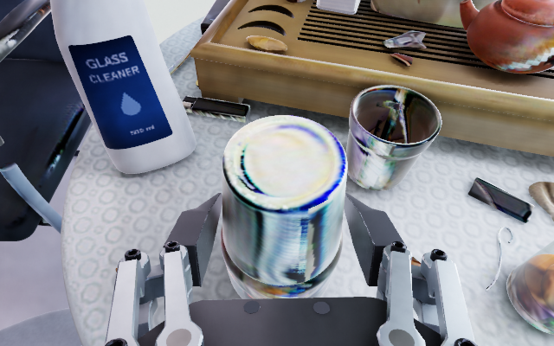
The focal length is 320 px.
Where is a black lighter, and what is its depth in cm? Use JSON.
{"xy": [228, 107], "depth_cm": 35.8}
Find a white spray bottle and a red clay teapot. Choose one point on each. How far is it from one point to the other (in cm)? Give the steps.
White spray bottle: at (162, 135), depth: about 28.5 cm
Red clay teapot: at (504, 35), depth: about 28.1 cm
Difference across the image: about 30.9 cm
Depth difference = 28.5 - 28.1 = 0.4 cm
Distance = sqrt(difference across the image^2 + depth difference^2) = sqrt(30.9^2 + 0.4^2) = 30.9 cm
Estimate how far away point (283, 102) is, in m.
0.346
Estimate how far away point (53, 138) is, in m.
0.636
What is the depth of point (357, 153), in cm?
27.6
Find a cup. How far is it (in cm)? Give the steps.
Pixel: (386, 157)
Opposite edges: (349, 176), (415, 91)
Size in pixels = sqrt((415 - 349)^2 + (176 - 91)^2) = 108 px
Real size: about 9.3 cm
Distance from the camera = focal length * real size / size in pixels = 320 * 9.3 / 108 = 27.6 cm
